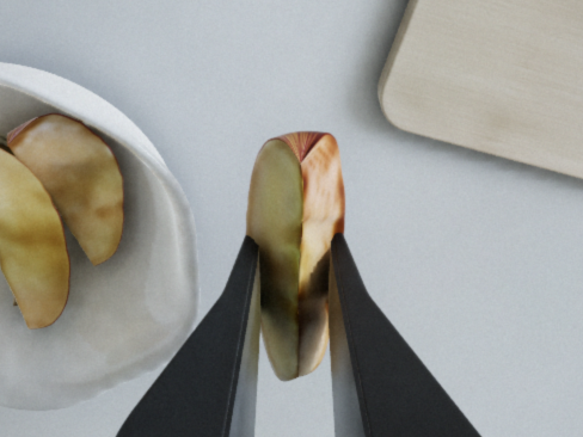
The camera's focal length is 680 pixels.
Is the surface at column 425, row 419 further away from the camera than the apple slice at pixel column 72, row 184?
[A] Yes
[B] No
B
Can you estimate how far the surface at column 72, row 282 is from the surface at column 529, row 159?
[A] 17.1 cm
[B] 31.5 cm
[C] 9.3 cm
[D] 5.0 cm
A
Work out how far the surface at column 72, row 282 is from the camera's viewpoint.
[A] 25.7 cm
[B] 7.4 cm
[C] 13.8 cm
A
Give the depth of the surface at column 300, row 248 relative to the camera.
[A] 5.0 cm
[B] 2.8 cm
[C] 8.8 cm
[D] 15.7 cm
D
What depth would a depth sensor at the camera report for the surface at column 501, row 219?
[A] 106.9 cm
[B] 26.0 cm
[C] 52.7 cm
B
